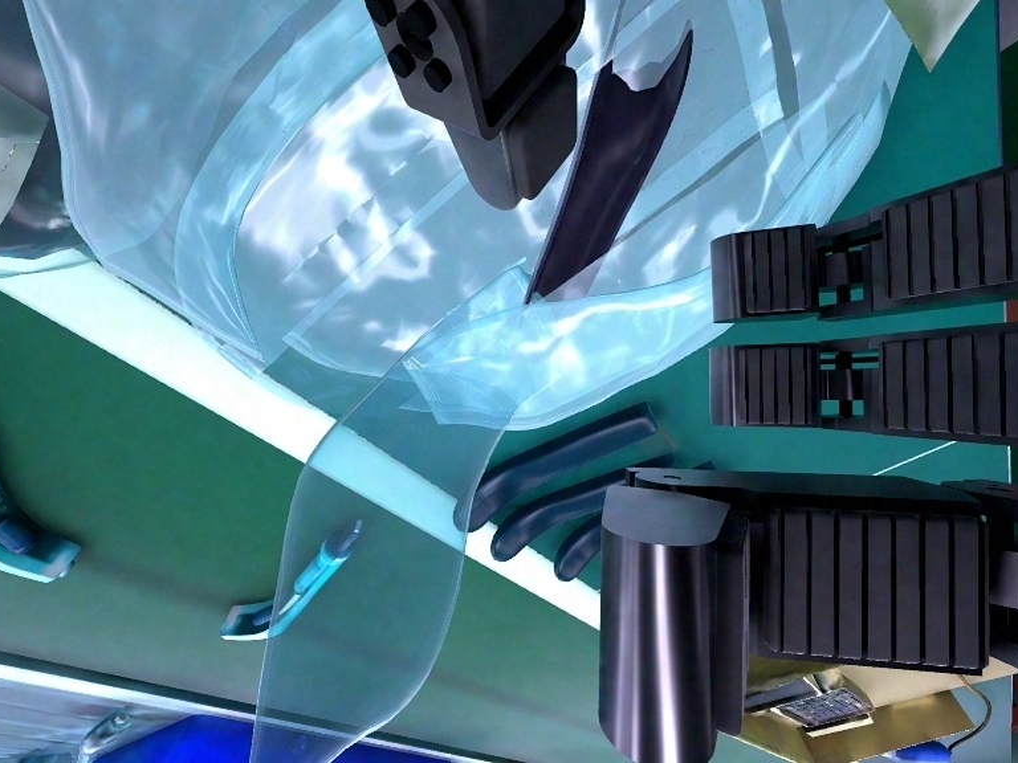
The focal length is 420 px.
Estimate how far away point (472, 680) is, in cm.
49.5
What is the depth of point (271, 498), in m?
0.269
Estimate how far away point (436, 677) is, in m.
0.482
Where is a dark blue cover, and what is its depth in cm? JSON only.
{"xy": [553, 508], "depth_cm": 26.6}
